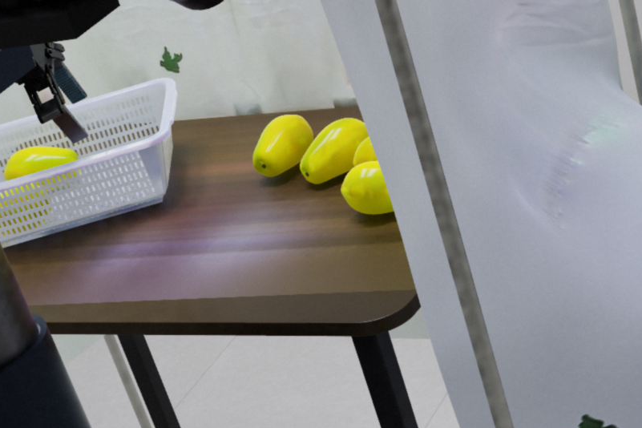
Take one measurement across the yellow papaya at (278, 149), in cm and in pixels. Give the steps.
Actual size ≈ 10.0 cm
Edges: (263, 175), (300, 116)
Size in the image = √((300 - 263)² + (175 - 116)²) = 70 px
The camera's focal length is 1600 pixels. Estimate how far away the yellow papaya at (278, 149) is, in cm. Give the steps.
Depth = focal length · actual size / size in the image = 1600 · 10.0 / 70 = 228.6 cm
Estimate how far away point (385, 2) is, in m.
1.45
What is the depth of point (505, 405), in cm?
166.7
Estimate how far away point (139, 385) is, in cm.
282.6
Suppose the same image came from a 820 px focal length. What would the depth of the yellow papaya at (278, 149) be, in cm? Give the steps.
Depth = focal length · actual size / size in the image = 820 · 10.0 / 70 = 117.1 cm
